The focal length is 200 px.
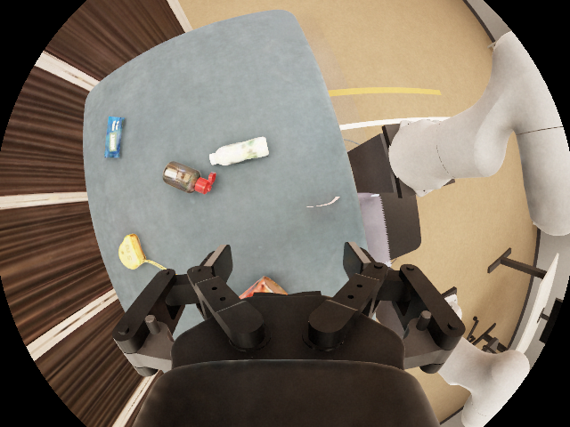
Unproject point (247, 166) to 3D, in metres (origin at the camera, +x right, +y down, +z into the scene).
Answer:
(-0.077, -0.095, 0.394)

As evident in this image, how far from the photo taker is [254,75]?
37.4 cm

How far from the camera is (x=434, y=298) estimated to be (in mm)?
66

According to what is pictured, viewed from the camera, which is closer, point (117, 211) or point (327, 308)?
point (327, 308)

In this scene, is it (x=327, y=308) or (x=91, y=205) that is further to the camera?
(x=91, y=205)

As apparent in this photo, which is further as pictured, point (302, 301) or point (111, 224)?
point (111, 224)

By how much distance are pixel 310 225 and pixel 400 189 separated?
22.2 cm

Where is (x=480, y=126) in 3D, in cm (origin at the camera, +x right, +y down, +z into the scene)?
(25.4, -11.3, 15.4)

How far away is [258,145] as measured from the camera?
1.160ft

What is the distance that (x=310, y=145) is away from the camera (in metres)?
0.395

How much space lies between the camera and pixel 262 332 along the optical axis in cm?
5.6

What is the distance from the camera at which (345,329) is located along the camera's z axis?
0.180 ft

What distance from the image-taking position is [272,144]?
392mm

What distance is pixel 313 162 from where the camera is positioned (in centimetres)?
39.9

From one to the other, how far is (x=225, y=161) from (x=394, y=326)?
0.668 metres

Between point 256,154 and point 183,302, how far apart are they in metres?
0.311

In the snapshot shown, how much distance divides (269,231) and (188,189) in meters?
0.183
